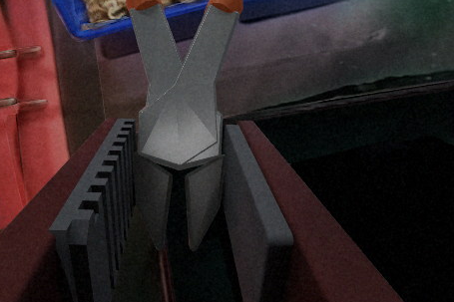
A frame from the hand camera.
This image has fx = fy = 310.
whats the distance to the surface at (14, 150) from the gripper fingers
I need it in mm.
Answer: Around 243 millimetres.
